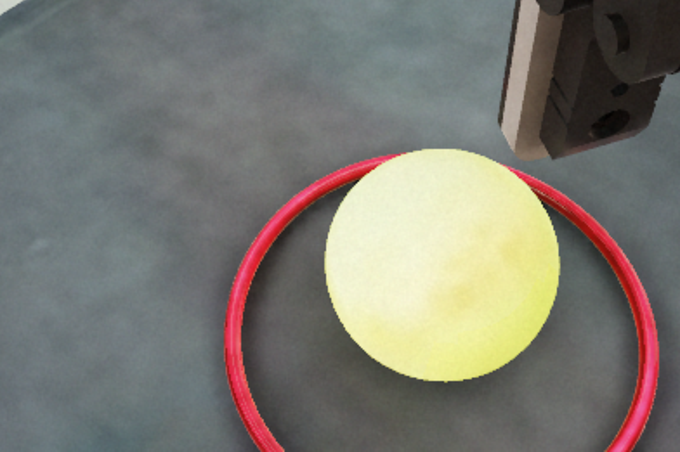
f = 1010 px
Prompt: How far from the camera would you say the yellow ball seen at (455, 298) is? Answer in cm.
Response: 25.8 cm

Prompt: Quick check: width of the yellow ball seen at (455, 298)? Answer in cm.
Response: 6.2 cm

